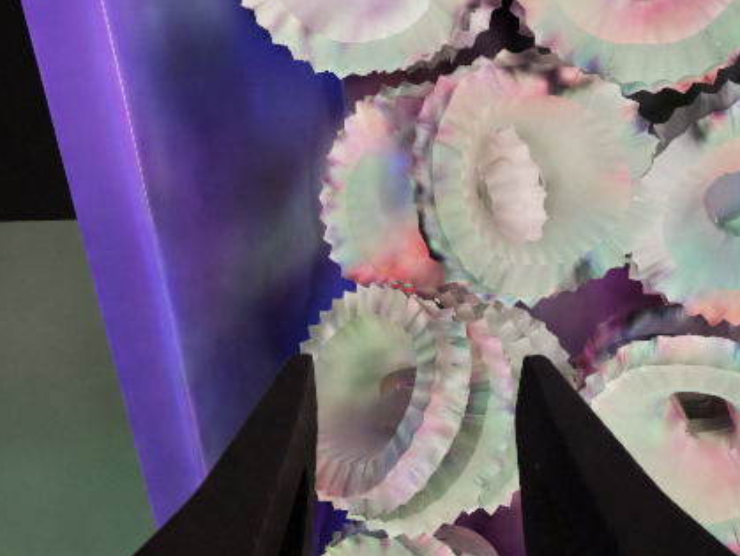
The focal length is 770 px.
(1) Estimate the distance from the camera to the spot at pixel (x=78, y=419). I need it in centimeters. Tell me briefly.
Solution: 97.0 centimetres from the camera.
(2) From where the camera sits, does the spot at pixel (x=619, y=512) lie nearer than the white ruffled ring at (x=380, y=341)? Return a boolean.
Solution: True
(3) Can you tell how far the spot at pixel (x=309, y=127) is from the camera (centimeters)? Tell me briefly.
Solution: Maybe 23.6 centimetres.
(4) The spot at pixel (x=43, y=500) — depth (centimeters)? Tell me briefly.
Solution: That's 105.2 centimetres.
(5) What depth would a depth sensor at the camera report for the spot at pixel (x=417, y=408) (centimeters)? Tell me briefly.
Solution: It's about 18.3 centimetres away.
(6) What's the distance from my viewpoint to the spot at pixel (x=126, y=352) (centimeters)? Tell me briefly.
Solution: The depth is 18.8 centimetres.
(7) What distance separates the spot at pixel (x=154, y=392) from the camera (centimeters)? Tell me briefly.
Solution: 19.0 centimetres.
